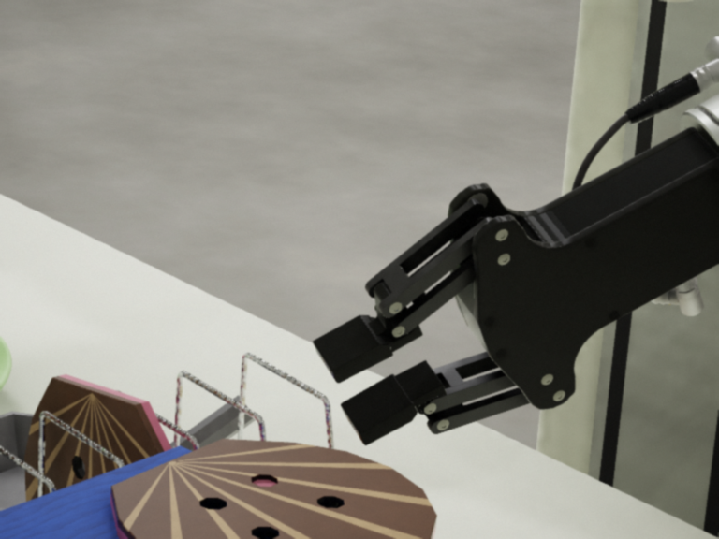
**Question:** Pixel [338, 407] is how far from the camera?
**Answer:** 138.8 cm

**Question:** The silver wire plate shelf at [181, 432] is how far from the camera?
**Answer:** 111.1 cm

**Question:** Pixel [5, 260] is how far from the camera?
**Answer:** 154.4 cm

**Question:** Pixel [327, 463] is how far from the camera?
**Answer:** 103.3 cm

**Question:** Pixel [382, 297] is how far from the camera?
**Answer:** 90.8 cm

